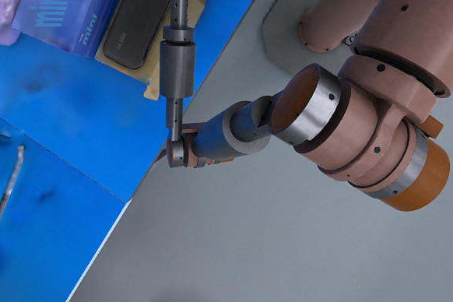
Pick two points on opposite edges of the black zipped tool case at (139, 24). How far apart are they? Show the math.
Real size ~ 10.7 cm
Opposite edges: (116, 14), (158, 32)
Size in the image = sqrt((158 - 116)**2 + (32 - 14)**2) = 46 px
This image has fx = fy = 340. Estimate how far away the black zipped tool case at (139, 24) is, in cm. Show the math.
Depth = focal length * real size / size in the image = 340 * 10.7 / 46 = 79.1 cm
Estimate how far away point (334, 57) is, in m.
1.537
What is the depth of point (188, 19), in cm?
80.5
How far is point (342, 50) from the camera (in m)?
1.532
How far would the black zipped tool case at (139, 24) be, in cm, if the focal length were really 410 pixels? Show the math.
Depth = focal length * real size / size in the image = 410 * 10.7 / 46 = 95.4 cm
